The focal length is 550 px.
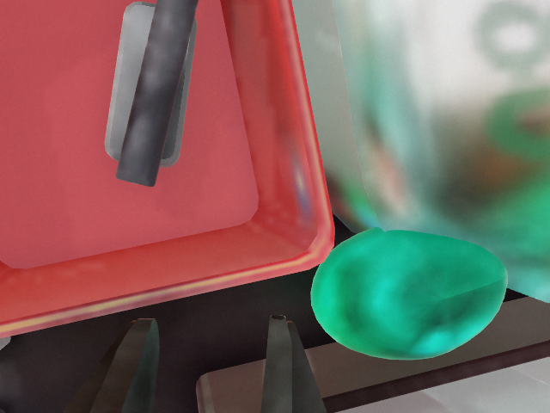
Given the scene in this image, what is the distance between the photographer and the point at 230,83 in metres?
0.160

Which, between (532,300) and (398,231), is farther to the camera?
(532,300)

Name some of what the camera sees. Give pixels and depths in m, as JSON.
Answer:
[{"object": "short grey pen", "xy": [140, 159], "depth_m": 0.133}]

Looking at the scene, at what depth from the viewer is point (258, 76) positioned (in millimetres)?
136

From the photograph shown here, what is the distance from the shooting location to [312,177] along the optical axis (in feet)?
0.367

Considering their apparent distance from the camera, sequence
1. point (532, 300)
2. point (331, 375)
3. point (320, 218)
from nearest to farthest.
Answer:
point (320, 218) < point (331, 375) < point (532, 300)

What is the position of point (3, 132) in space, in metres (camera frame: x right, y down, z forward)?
(-0.073, -0.020, 0.149)

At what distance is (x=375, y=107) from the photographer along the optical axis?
119mm

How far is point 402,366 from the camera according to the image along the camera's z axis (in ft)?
0.447

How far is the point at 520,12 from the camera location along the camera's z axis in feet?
0.383

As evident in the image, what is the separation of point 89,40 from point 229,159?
51 mm

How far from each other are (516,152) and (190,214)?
3.42 inches

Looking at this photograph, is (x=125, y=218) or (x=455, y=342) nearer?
(x=455, y=342)

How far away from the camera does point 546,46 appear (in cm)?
11.8

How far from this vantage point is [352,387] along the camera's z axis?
0.129 m

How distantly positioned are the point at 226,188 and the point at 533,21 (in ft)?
0.288

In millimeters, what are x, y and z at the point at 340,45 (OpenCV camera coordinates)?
(15, -36, 123)

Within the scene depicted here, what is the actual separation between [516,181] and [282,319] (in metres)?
0.067
